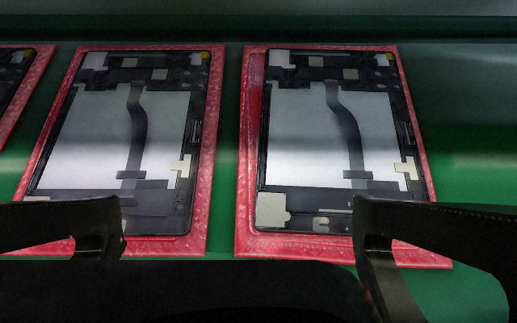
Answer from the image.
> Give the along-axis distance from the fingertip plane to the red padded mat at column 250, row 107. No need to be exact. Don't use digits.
thirty-one centimetres
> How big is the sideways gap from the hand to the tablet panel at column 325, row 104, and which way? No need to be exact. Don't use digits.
right: eight centimetres
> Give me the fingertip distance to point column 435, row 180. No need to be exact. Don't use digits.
thirty-one centimetres
